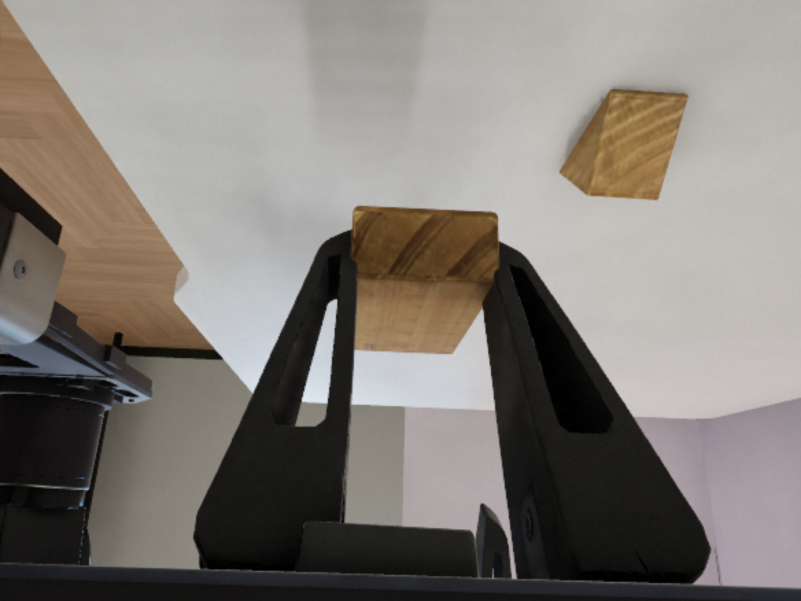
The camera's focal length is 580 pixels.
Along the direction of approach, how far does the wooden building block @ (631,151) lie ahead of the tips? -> 7.3cm.
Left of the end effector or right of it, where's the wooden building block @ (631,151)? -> Right.
